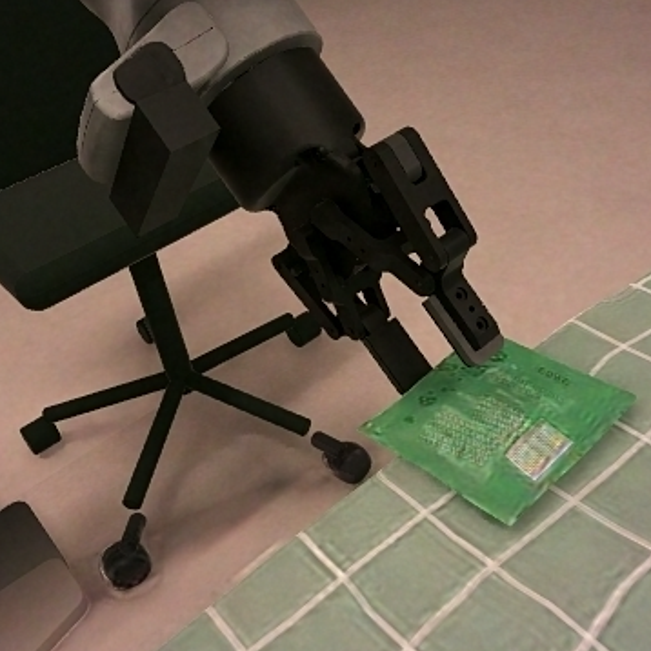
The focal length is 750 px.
**Estimate the camera's range to the green packet seen at (x=510, y=428).
Options: 9.0 cm | 68.0 cm | 34.7 cm | 17.7 cm**
34.7 cm

**How far does the spot at (x=431, y=253) lie from the point of view of this shot?
Options: 18.9 cm | 31.4 cm**
31.4 cm

**Does the camera see the spot at (x=162, y=355) at a greater distance than the spot at (x=586, y=426)?
Options: Yes | No**
Yes

**How far would I have to move to get from the green packet seen at (x=510, y=428) to the spot at (x=431, y=253) in a straight line?
Options: 13.1 cm | 6.6 cm | 9.3 cm**
9.3 cm

